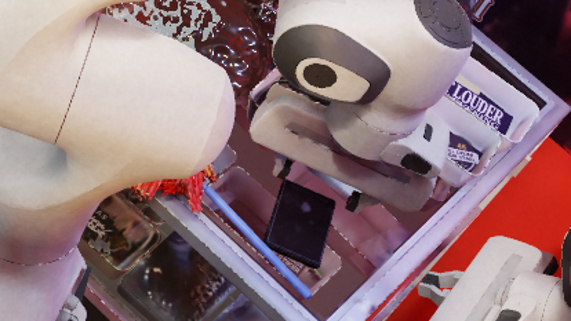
**Question:** The white sticker tray at (487, 86) closer than 7 feet to the lens?
A: Yes
B: No
**Answer:** A

**Question:** Pixel (379, 55) and pixel (480, 113): distance?
A: 1.5 feet
B: 2.9 feet
**Answer:** A

**Question:** I want to know how far pixel (58, 105) is from the camera.
A: 18.8 feet
B: 5.7 feet
C: 10.4 feet
D: 3.2 feet
**Answer:** D

**Question:** When you look at this photo, can you tell me which of the two, pixel (442, 161) or pixel (502, 272), is positioned farther away from the camera that took it?
A: pixel (502, 272)
B: pixel (442, 161)
**Answer:** A

**Question:** Determine the additional camera distance of pixel (196, 244) over pixel (133, 109).
A: 1.4 feet
B: 3.4 feet
C: 2.2 feet
D: 0.9 feet
**Answer:** A

**Question:** Quick one: depth of pixel (379, 55)?
A: 4.0 feet
B: 13.9 feet
C: 7.4 feet
**Answer:** A

